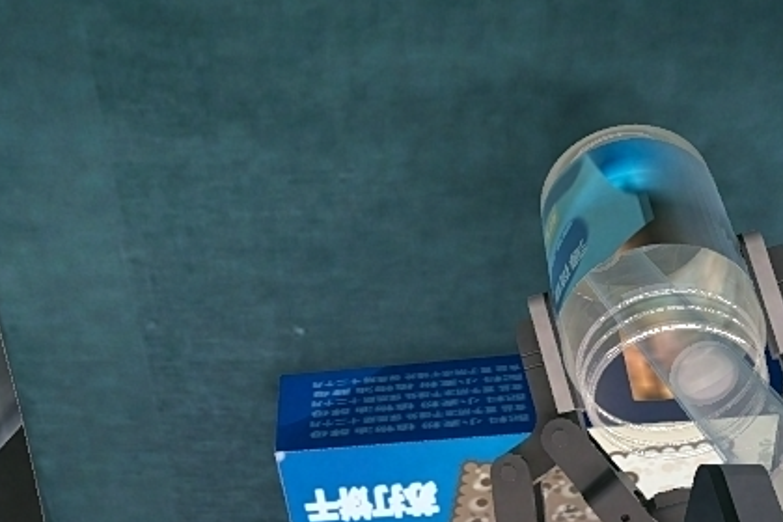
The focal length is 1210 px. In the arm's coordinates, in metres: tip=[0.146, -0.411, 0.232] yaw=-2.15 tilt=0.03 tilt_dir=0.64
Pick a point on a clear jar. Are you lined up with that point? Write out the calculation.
Clear jar: at (631, 250)
Spot straight below the gripper: above the picture
Error right in the picture ≈ 0.074 m
Error up in the picture ≈ -0.087 m
Picture right, in the arm's axes = (cos(yaw), sin(yaw)) = (cos(-2.15), sin(-2.15)) = (-0.547, -0.837)
Picture up, in the arm's axes = (-sin(yaw), cos(yaw)) = (0.837, -0.547)
Move = error right × picture right + error up × picture up = 0.074 × (-0.547, -0.837) + (-0.087) × (0.837, -0.547) = (-0.113, -0.014) m
Goal = tip + move = (0.146, -0.411) + (-0.113, -0.014) = (0.033, -0.425) m
Length of the move = √((-0.113)² + (-0.014)²) = 0.114 m
Lined up (within 0.02 m)? 0.114 ≥ 0.02, so no
